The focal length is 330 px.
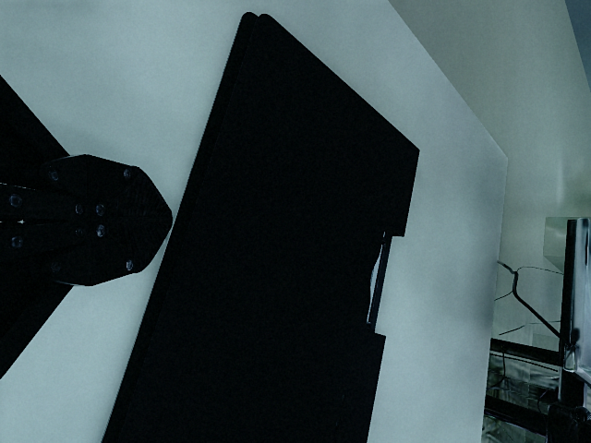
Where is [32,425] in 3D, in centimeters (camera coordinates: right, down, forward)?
(-13.4, 10.5, 17.0)

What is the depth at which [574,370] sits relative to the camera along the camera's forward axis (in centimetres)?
44.5

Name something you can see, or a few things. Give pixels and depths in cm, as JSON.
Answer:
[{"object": "black clipboard folder", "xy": [284, 166], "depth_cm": 26.4}]

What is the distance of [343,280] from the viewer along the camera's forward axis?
0.31 meters

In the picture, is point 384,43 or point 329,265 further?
point 384,43

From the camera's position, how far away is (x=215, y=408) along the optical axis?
0.23 meters

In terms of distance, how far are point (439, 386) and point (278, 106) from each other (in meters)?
0.45

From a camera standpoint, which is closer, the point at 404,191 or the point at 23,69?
the point at 23,69

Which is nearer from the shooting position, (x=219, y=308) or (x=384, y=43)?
(x=219, y=308)

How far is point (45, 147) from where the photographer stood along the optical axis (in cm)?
10.6

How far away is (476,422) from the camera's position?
0.57 meters

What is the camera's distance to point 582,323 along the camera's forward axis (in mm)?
478

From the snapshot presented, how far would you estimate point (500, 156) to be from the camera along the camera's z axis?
648 mm

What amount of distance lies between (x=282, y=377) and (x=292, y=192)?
147mm

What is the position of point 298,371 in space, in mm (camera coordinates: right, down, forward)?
(3, 122, 272)

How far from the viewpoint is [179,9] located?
0.726 ft

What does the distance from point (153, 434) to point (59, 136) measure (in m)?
0.18

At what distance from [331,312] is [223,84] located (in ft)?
0.68
